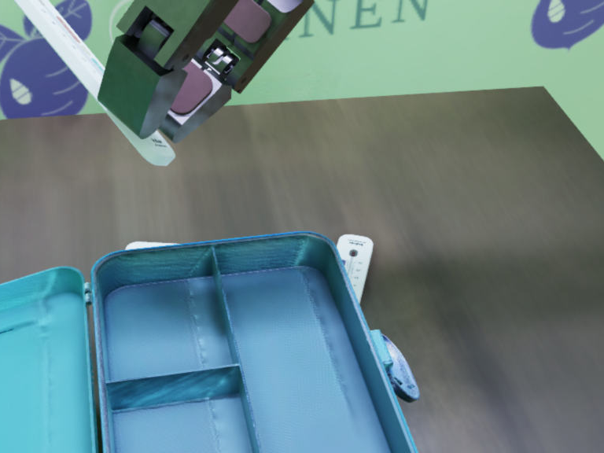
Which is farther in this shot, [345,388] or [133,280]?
[133,280]

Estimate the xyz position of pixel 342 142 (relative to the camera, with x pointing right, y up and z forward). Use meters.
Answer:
(0.042, 0.086, 0.947)

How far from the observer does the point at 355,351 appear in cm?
56.7

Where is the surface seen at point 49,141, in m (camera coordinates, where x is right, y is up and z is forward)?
(-0.254, 0.085, 0.925)

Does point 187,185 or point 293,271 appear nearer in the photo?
point 293,271

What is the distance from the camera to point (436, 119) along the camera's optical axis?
3.254 ft

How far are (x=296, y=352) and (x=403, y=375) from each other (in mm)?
67

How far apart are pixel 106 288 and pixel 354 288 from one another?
0.235 meters

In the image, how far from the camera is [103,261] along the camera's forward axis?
1.927 feet

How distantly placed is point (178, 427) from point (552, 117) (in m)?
0.638

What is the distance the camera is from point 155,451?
0.505 metres

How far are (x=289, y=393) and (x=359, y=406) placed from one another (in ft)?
0.138

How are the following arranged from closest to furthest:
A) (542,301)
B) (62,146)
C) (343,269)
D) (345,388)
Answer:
(345,388) < (343,269) < (542,301) < (62,146)

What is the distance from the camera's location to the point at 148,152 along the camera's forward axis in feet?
1.720

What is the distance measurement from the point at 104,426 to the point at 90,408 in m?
0.018

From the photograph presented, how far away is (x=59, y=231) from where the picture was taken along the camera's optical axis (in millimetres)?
814

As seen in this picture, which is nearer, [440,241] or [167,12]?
[167,12]

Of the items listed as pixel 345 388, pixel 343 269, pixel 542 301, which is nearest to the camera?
pixel 345 388

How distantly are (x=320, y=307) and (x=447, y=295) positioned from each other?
202mm

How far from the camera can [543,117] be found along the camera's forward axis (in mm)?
1004

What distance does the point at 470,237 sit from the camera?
0.833 m

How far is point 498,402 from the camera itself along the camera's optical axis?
2.234 ft

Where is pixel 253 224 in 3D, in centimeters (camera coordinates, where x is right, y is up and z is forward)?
(-4.4, 0.2, 83.4)
